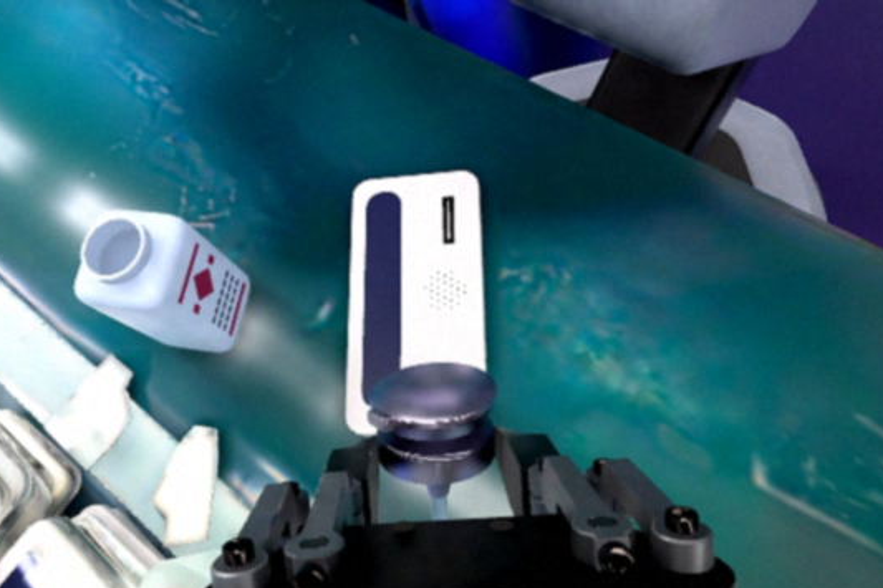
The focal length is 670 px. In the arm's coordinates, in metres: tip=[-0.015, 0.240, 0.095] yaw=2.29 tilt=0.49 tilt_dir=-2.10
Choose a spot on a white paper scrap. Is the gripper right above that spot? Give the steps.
White paper scrap: pixel (193, 491)
Going straight down, the gripper lands at: (474, 472)
Error right in the picture ~ -0.157 m
Error up in the picture ~ 0.002 m
Picture right, in the arm's axes = (cos(yaw), sin(yaw)) = (cos(2.29), sin(2.29)) = (-0.659, 0.752)
Picture up, in the arm's axes = (-sin(yaw), cos(yaw)) = (-0.752, -0.659)
Move = error right * picture right + error up * picture up = -0.157 * (-0.659, 0.752) + 0.002 * (-0.752, -0.659) = (0.102, -0.119) m
Goal = tip + move = (-0.015, 0.240) + (0.102, -0.119) = (0.087, 0.121) m
Length of the move = sqrt(0.102**2 + (-0.119)**2) = 0.157 m
Lined up (within 0.02 m)? 0.157 >= 0.02, so no
